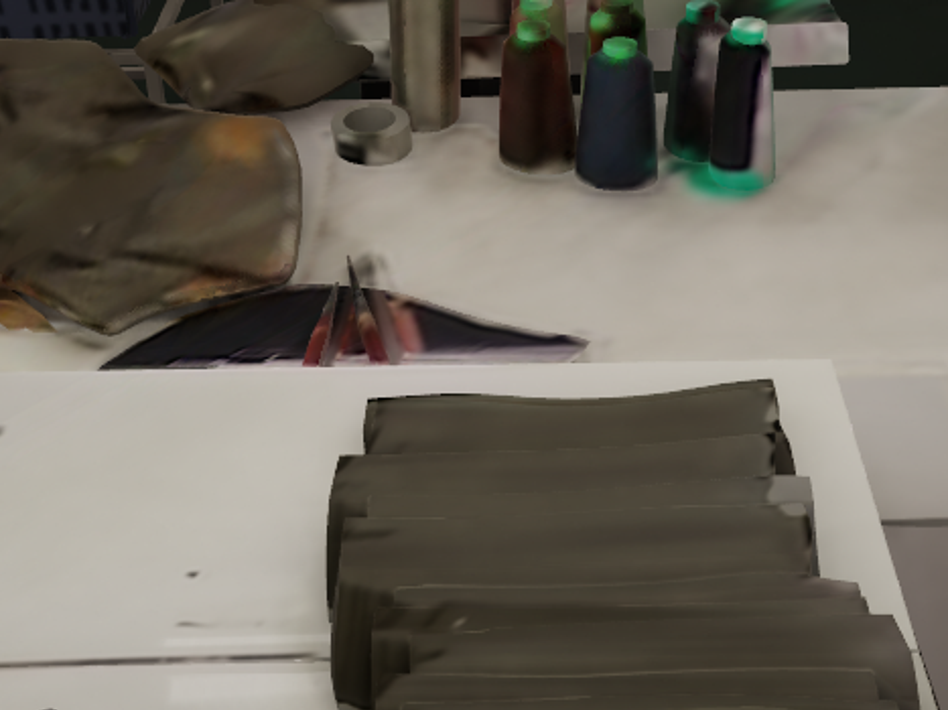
I want to know how far the tape roll near (x=366, y=128) is from the camera. I need it in m. Reply in plain English.
About 1.38 meters from the camera.

How about the tape roll near (x=366, y=128), does it exceed 0.11 meters across? Reply YES or NO.
NO

